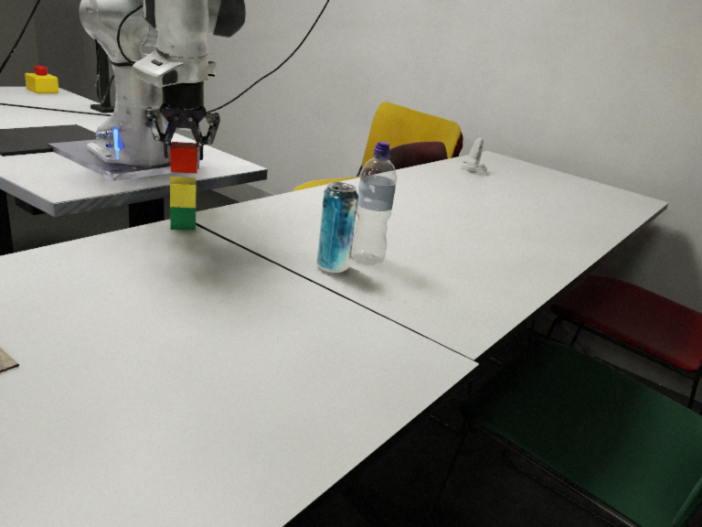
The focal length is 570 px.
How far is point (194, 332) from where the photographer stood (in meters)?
0.872

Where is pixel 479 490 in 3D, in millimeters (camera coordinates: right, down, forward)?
(370, 654, 1626)

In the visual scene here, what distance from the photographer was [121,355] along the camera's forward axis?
2.628 ft

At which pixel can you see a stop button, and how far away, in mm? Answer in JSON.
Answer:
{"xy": [45, 85], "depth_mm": 2161}

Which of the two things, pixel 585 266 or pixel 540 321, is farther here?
pixel 540 321

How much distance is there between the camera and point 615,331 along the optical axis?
65.35 inches

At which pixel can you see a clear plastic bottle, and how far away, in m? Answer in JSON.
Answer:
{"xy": [371, 236], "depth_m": 1.140}

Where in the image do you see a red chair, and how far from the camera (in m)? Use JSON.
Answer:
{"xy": [639, 323], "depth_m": 1.763}

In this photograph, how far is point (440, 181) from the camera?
184.0 cm

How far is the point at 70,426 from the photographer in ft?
2.195

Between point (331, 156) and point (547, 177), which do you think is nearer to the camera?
point (547, 177)

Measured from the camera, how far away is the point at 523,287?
1.161 meters

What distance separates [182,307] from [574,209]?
4.229 feet

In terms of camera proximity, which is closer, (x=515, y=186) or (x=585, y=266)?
(x=585, y=266)

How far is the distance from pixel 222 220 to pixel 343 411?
26.75 inches

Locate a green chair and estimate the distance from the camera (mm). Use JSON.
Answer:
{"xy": [558, 424], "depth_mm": 1217}

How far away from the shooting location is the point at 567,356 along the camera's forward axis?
144.4 centimetres

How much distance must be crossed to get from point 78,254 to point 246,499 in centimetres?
65.1

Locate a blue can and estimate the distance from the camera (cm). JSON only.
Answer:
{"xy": [342, 224], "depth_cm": 107.0}

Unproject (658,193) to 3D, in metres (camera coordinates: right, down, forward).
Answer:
(1.160, -0.264, 2.084)

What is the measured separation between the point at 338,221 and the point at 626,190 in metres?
1.463

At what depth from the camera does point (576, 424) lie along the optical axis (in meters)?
1.228
